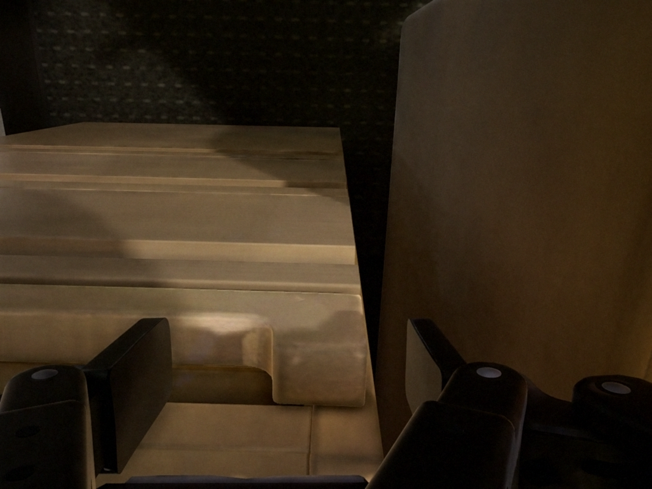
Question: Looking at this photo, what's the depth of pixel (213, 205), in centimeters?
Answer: 27.5 centimeters

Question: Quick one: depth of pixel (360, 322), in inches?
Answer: 5.9 inches

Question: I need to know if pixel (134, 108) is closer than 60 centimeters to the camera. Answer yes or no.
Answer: no

